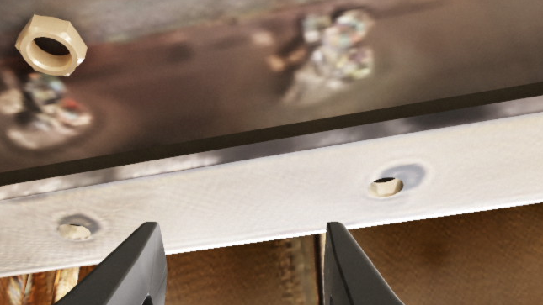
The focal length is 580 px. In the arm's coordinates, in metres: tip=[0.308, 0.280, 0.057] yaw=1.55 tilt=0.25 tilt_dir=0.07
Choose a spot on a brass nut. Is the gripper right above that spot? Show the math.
Brass nut: pixel (34, 55)
Going straight down, the gripper lands at: (247, 6)
Gap right in the image ≈ -0.063 m
Gap up in the image ≈ -0.010 m
Image right, in the arm's axes = (cos(yaw), sin(yaw)) = (cos(1.55), sin(1.55)) = (0.021, 1.000)
Image up, in the arm's axes = (-sin(yaw), cos(yaw)) = (-1.000, 0.021)
Move = gap right × image right + gap up × image up = -0.063 × (0.021, 1.000) + (-0.010) × (-1.000, 0.021) = (0.009, -0.063) m
Goal = tip + move = (0.308, 0.280) + (0.009, -0.063) = (0.317, 0.217) m
Distance to move = √(0.009² + (-0.063)²) = 0.064 m
Lined up (within 0.02 m)? 0.064 ≥ 0.02, so no
